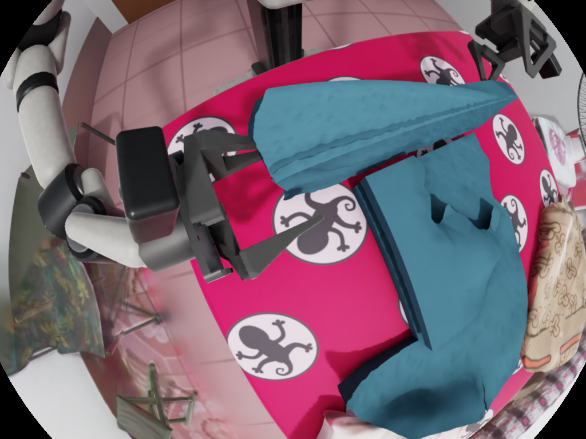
closer to camera (the teal garment located at <450, 367> vs the small green seat located at <136, 418>): the teal garment
the spot at <329, 135> depth from viewpoint: 5.7 inches
dist the spot at <304, 192> to the teal garment located at <450, 367>: 13.8 inches
measured depth of the spot at <538, 224>: 10.7 inches
